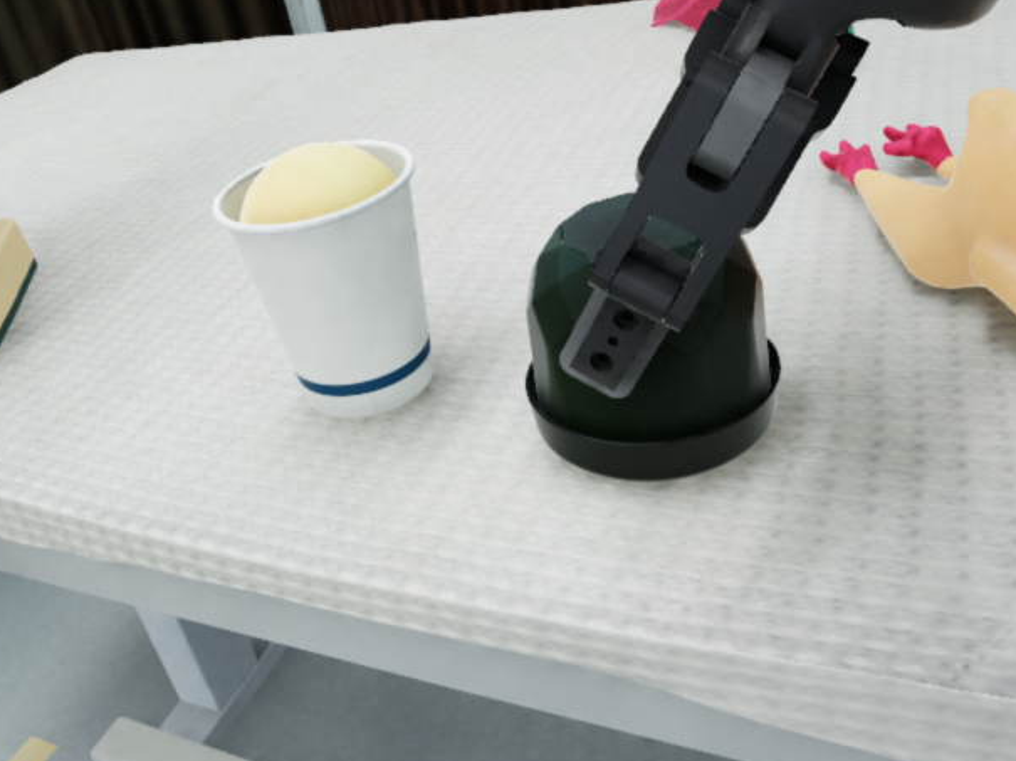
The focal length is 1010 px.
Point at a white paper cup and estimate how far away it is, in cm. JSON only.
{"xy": [366, 328], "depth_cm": 35.6}
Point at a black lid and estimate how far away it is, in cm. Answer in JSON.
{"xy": [709, 454], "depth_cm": 30.5}
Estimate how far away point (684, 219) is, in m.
0.220
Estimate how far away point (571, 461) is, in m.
0.324
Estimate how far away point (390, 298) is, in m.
0.355
